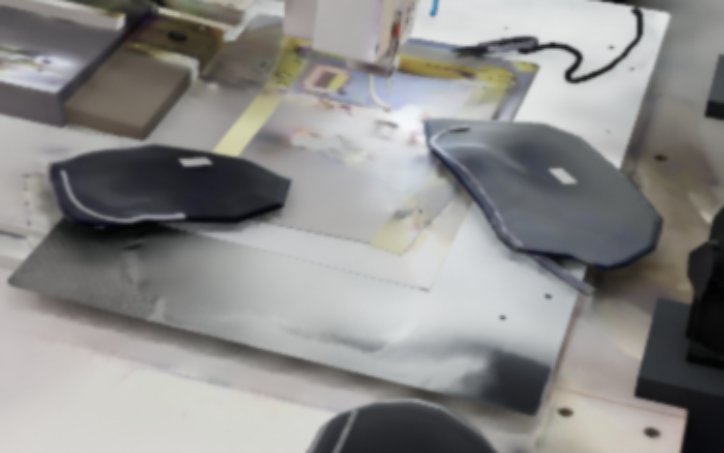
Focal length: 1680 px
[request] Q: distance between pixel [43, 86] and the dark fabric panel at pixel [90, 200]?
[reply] around 0.21 m
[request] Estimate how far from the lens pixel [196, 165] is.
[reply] around 1.79 m
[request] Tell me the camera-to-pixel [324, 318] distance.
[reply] around 1.59 m
